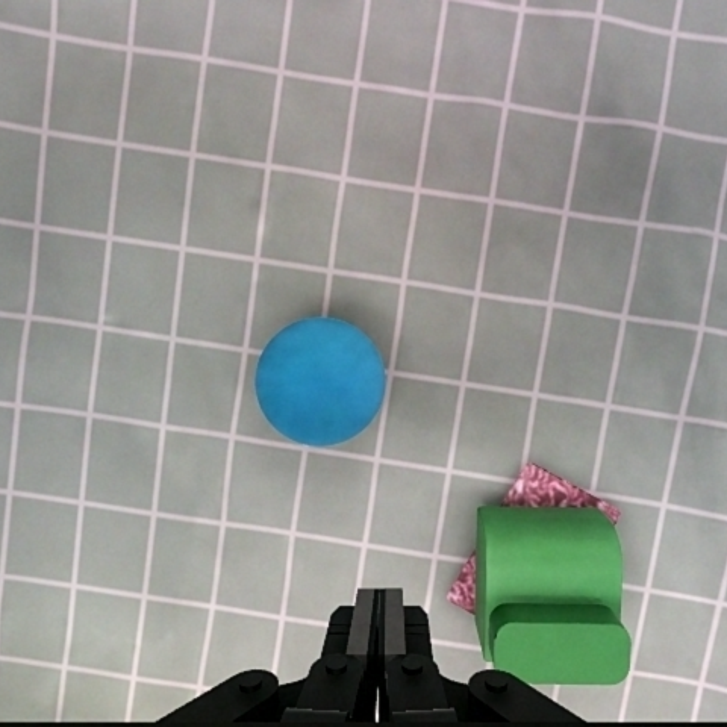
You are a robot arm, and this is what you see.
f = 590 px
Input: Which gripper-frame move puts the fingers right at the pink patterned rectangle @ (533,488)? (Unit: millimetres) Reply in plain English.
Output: 76 mm to the right, 0 mm up and 136 mm forward from the fingertips.
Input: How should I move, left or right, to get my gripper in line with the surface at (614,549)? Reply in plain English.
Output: Hmm, right.
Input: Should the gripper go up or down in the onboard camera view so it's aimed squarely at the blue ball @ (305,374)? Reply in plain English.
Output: Up from the camera's view.
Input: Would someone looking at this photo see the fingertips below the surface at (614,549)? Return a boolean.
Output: True.
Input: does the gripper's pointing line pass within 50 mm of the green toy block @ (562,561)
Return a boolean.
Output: False
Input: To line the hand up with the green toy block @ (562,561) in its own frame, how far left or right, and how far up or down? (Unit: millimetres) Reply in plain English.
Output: To center the green toy block @ (562,561) on the tool axis, the gripper moves 82 mm to the right and 23 mm down.
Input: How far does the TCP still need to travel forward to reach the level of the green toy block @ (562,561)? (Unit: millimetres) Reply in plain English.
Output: Roughly 101 mm.
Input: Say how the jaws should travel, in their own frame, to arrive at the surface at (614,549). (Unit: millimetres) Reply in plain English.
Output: The TCP reaches the surface at (614,549) after a tool-frame translation of 107 mm to the right, 19 mm down and 103 mm forward.
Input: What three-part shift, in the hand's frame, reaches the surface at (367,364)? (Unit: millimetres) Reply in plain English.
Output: 8 mm to the left, 69 mm up and 95 mm forward.
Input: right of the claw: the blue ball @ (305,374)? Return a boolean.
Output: False
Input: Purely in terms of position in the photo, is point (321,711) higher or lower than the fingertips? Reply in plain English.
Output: In the photo, point (321,711) appears lower than the fingertips.
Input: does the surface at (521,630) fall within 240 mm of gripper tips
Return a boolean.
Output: True
